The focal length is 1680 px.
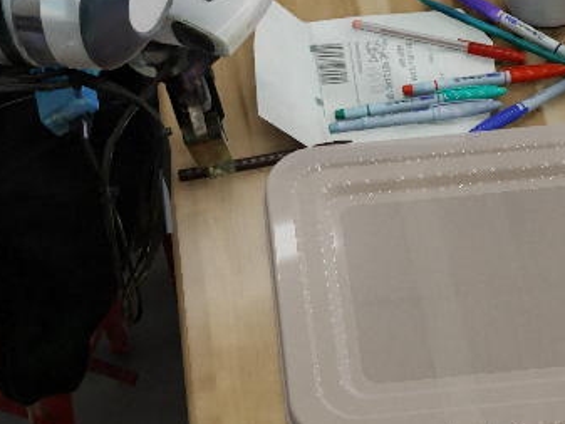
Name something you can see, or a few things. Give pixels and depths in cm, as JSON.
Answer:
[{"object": "light blue-gray marker", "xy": [394, 121], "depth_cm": 135.0}, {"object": "plastic storage bin lid", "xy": [448, 339], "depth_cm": 121.5}]

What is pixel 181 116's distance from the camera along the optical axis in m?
1.243

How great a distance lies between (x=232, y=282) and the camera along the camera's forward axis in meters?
1.266

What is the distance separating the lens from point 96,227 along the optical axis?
1.644 m

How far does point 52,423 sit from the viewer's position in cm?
186.1

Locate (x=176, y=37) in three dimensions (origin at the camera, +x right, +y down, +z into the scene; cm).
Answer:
(-7.1, -11.8, 113.4)

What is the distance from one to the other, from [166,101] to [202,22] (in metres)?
0.278

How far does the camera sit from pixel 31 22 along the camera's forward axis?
1018mm

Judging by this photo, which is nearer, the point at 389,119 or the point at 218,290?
the point at 218,290

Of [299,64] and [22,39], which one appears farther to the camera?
[299,64]

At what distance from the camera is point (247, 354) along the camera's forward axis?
122.4cm

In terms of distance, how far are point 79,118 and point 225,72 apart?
29.1cm

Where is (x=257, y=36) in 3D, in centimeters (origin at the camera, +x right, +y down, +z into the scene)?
(-2.0, -14.3, 136.3)

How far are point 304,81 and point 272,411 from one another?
31.1 cm

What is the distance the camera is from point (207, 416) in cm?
119.1

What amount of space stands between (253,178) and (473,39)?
0.774 feet

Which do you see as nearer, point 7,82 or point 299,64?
point 7,82

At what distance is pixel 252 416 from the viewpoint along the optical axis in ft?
3.903
